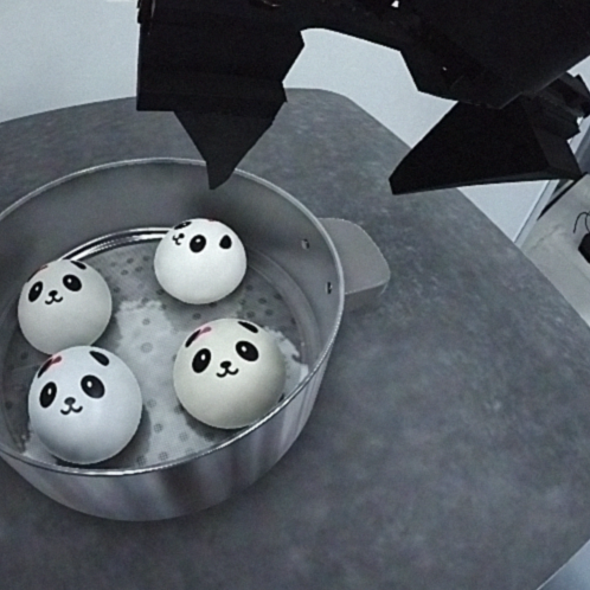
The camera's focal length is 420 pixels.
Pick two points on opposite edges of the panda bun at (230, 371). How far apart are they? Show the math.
Physical size ≈ 6.6 cm
Edges: (182, 404), (275, 342)
Apparent size = √((275 - 182)² + (404 - 342)²) = 112 px
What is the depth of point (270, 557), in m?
0.200
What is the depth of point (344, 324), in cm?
32.0
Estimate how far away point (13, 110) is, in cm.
43.6
